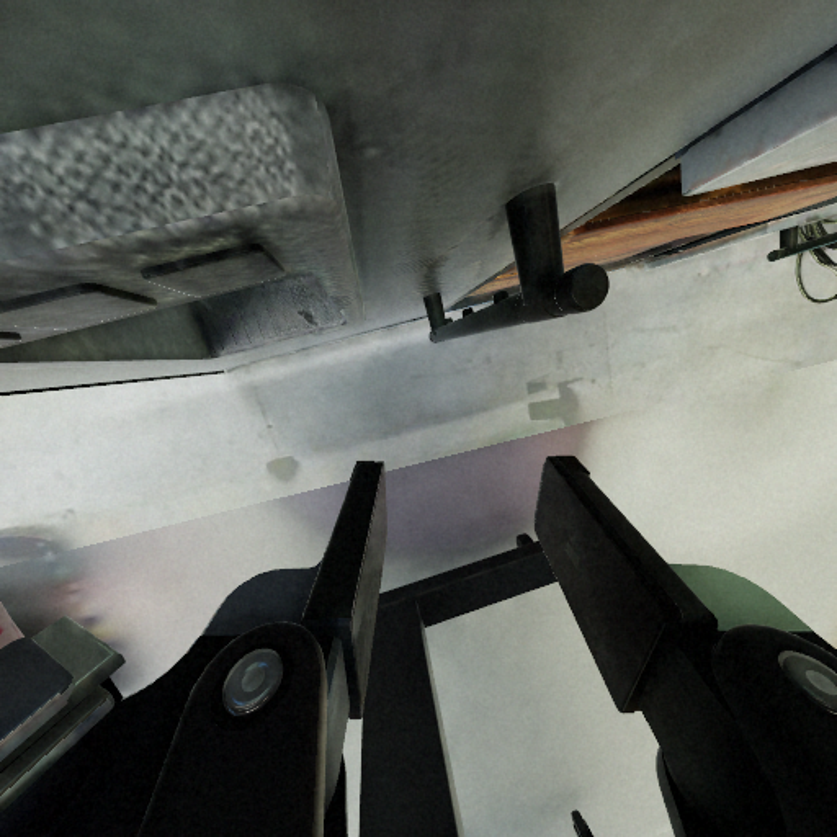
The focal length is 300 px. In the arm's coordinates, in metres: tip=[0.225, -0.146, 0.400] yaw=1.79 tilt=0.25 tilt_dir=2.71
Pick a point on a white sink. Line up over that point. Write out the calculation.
White sink: at (788, 118)
Going straight down, the gripper lands at: (385, 376)
Error right in the picture ~ 0.080 m
Error up in the picture ~ 0.090 m
Picture right, in the arm's axes = (cos(yaw), sin(yaw)) = (cos(1.79), sin(1.79)) = (-0.217, 0.976)
Picture up, in the arm's axes = (-sin(yaw), cos(yaw)) = (-0.976, -0.217)
Move = error right * picture right + error up * picture up = 0.080 * (-0.217, 0.976) + 0.090 * (-0.976, -0.217) = (-0.105, 0.059) m
New position = tip + move = (0.225, -0.146) + (-0.105, 0.059) = (0.120, -0.087) m
Distance to move = sqrt((-0.105)**2 + 0.059**2) = 0.120 m
Lined up before moving (within 0.02 m)? 0.120 >= 0.02, so no
